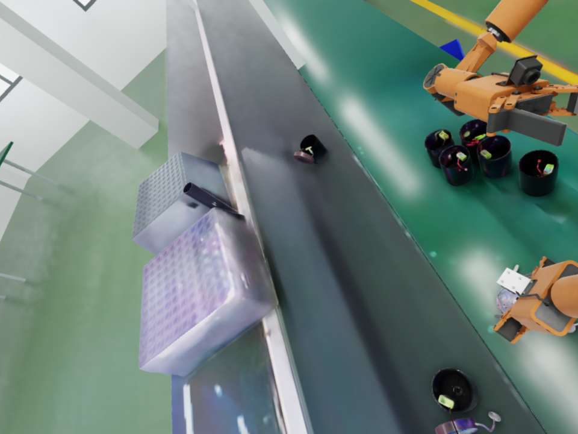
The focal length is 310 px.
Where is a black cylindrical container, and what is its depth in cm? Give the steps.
Pixel: (542, 183)
Edge pixels: (538, 149), (538, 196)
Size in the image = 196 − 149 = 47 px
Actual size ≈ 9.0 cm
Depth = focal length × actual size / size in the image = 310 × 9.0 / 47 = 59.4 cm
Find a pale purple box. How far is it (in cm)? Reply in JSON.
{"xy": [218, 268], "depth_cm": 78.2}
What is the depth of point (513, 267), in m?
0.57
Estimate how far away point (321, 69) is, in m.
1.21
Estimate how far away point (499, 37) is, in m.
0.52
